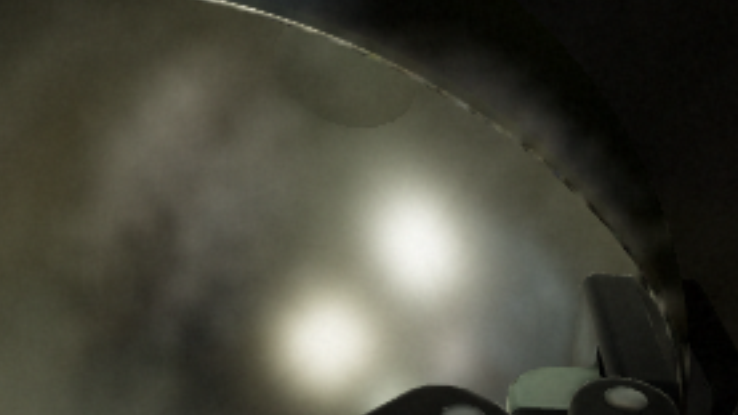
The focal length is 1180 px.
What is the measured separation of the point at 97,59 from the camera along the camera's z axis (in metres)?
0.19

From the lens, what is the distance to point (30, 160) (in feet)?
0.65

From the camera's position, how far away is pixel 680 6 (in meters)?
0.24

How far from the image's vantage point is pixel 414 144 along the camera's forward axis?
0.20m

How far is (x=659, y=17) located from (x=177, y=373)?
0.12 m

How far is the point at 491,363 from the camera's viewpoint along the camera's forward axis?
20.2 centimetres

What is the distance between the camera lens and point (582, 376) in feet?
0.47

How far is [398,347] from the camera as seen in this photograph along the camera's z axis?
0.699ft

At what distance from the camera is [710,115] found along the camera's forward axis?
254 mm

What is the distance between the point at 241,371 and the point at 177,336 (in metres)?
0.01

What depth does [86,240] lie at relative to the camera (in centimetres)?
20.9

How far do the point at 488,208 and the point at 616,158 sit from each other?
6.9 cm

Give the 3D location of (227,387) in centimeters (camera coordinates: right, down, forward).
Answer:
(-2.6, 3.3, 21.7)

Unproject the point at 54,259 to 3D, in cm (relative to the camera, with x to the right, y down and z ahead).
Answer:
(-5.4, 0.9, 20.6)

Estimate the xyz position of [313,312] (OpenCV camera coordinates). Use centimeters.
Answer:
(-1.0, 1.9, 21.8)
